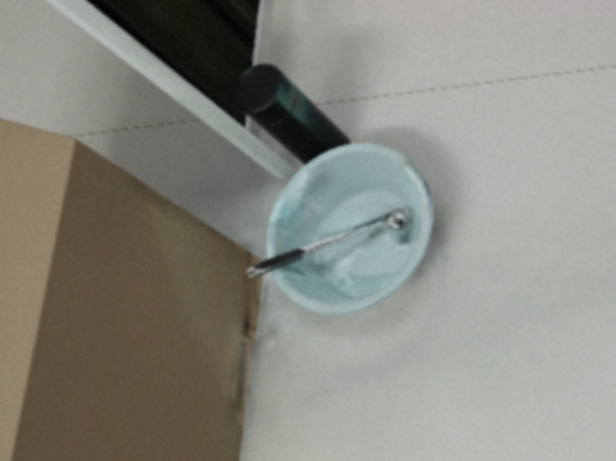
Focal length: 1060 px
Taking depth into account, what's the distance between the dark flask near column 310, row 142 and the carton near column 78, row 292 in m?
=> Approximately 0.43 metres
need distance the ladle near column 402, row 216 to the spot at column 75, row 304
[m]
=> Approximately 0.50 metres
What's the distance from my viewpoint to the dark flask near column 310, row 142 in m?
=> Approximately 1.51 metres
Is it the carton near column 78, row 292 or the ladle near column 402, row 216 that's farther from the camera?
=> The ladle
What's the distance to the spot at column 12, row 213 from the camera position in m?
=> Approximately 1.25 metres
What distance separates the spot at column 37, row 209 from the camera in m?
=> Approximately 1.23 metres
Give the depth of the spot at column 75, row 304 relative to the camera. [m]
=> Approximately 1.22 metres
